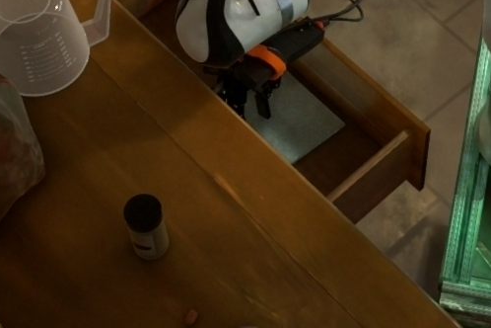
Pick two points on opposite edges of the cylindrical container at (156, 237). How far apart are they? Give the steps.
Actual size ≈ 4.1 cm
Edge pixels: (133, 245), (167, 235)
Apparent size = √((167 − 133)² + (245 − 235)²) = 35 px
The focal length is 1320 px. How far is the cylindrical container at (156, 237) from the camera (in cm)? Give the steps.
Depth = focal length × actual size ÷ apparent size = 1320 × 4.1 ÷ 35 = 154.6 cm
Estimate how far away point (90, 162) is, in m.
1.63
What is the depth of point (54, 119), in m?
1.67
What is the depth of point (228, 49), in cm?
159.7
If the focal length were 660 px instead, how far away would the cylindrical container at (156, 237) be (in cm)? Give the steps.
Depth = focal length × actual size ÷ apparent size = 660 × 4.1 ÷ 35 = 77.3 cm
